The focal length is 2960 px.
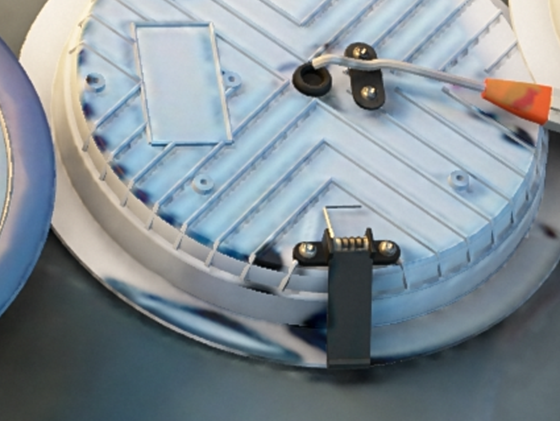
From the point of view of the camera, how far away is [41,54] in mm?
912

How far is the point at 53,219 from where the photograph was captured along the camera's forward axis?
34.43 inches

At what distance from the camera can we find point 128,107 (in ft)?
2.884

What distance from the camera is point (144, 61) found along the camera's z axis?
891mm

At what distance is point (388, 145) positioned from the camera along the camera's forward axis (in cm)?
88.7

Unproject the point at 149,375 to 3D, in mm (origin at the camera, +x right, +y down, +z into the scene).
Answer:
(-37, 47, 851)

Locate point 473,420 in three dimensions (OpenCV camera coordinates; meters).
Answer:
(0.056, 0.060, 0.860)

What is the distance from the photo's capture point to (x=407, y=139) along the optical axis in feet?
2.919

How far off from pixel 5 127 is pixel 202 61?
7.1cm

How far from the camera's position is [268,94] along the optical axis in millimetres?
891

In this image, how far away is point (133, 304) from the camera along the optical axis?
86.1 cm

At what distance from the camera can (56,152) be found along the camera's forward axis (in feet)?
2.920

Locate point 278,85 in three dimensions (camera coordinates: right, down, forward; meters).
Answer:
(0.000, -0.038, 0.894)
